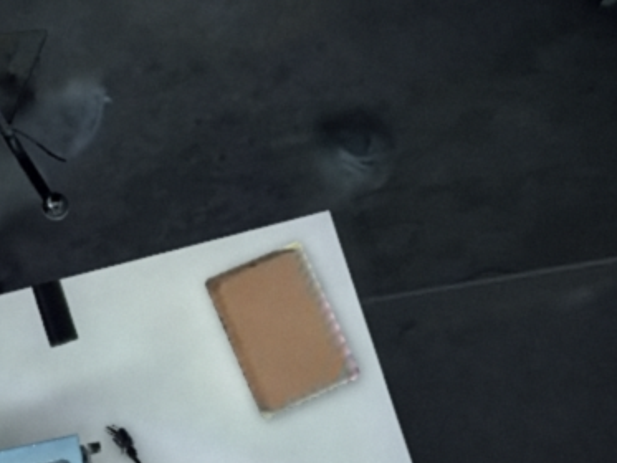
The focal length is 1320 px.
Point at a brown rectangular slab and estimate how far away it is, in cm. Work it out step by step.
Pixel: (272, 353)
Edges: (251, 260), (312, 398)
Size in the image = sqrt((312 - 251)^2 + (398 - 260)^2) = 151 px
Real size: about 26.7 cm
Distance = focal length * real size / size in the image = 1320 * 26.7 / 151 = 233.4 cm
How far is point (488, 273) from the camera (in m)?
3.260
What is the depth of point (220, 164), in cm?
327.1
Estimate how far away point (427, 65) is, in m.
3.446
